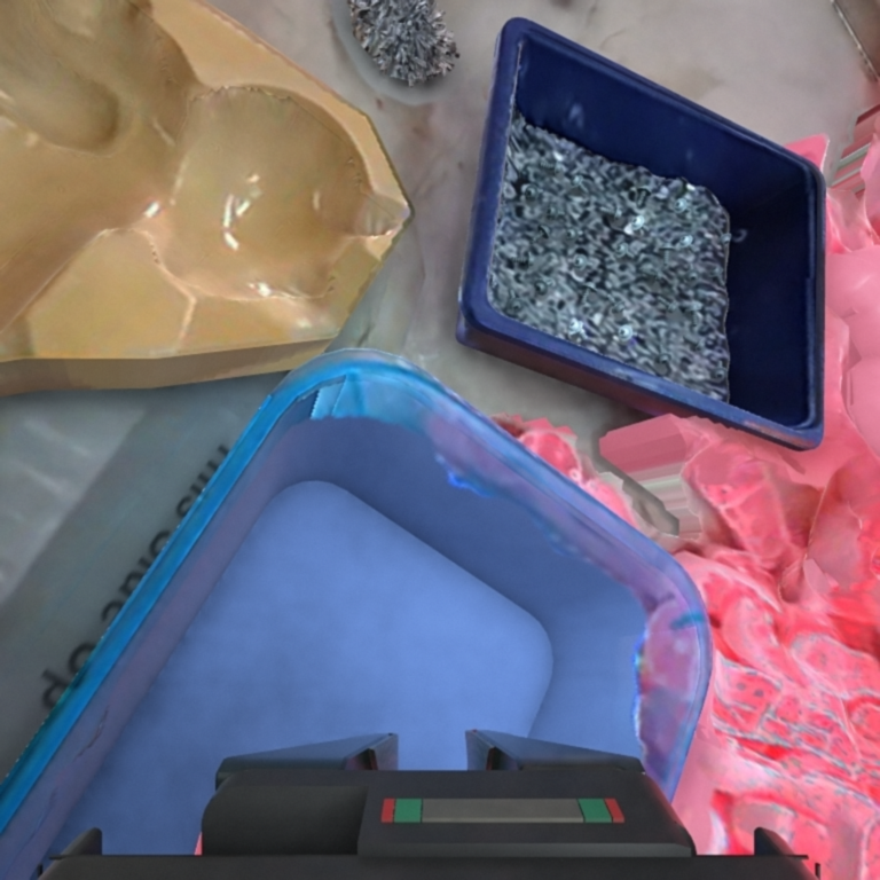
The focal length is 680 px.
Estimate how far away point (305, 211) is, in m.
0.259
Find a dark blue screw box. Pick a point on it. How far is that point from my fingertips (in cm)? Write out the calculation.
Where the fingertips would meet: pixel (434, 763), depth ≈ 18.1 cm
Dark blue screw box: pixel (768, 225), depth ≈ 35.3 cm
Ahead = object depth - fingertip depth = 35.3 - 18.1 = 17.2 cm
Right of the fingertips ≈ 17.3 cm
Down from the fingertips ≈ -19.8 cm
Straight-line distance = sqrt(ahead^2 + right^2 + down^2) = sqrt(17.2^2 + 17.3^2 + (-19.8)^2) = 31.4 cm
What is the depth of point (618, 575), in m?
0.250
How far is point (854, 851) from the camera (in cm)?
22.4
